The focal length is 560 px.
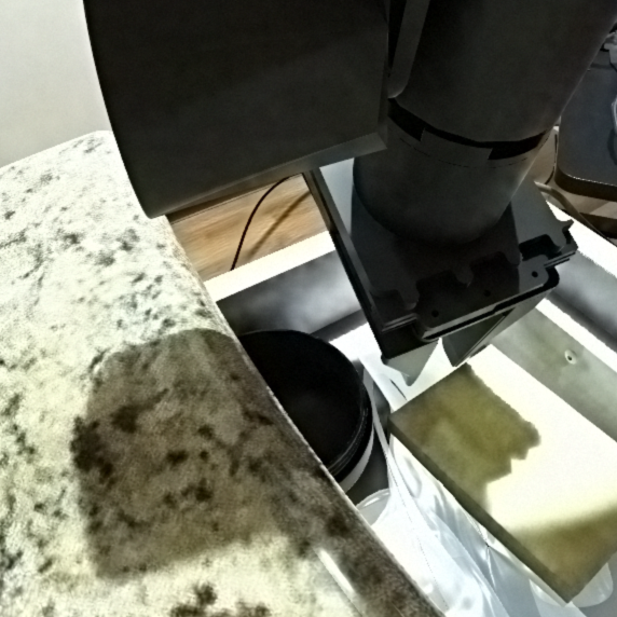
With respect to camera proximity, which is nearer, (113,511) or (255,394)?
(113,511)

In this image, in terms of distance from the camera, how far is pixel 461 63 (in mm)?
106

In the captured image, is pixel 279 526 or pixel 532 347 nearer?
pixel 279 526

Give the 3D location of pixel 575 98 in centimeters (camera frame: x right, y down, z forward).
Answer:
(26.5, -21.0, 48.6)

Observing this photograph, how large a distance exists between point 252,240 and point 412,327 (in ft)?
4.58

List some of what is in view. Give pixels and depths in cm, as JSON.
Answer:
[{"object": "yellow sponge", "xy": [478, 439], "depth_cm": 22.9}]

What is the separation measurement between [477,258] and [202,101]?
0.12m

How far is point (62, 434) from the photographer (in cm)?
13.6

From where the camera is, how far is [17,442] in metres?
0.14

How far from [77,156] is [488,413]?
8.65 inches

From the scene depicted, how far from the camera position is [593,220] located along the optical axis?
1.35m

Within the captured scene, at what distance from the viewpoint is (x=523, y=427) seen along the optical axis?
0.23 m

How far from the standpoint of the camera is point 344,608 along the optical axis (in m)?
0.10

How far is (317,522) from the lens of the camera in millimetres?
115

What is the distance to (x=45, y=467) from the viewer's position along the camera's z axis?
0.13 m

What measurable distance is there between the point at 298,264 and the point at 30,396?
164mm

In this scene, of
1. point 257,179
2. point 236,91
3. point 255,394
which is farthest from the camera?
point 255,394

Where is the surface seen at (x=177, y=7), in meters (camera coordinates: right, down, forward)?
(-0.022, -0.045, 0.076)
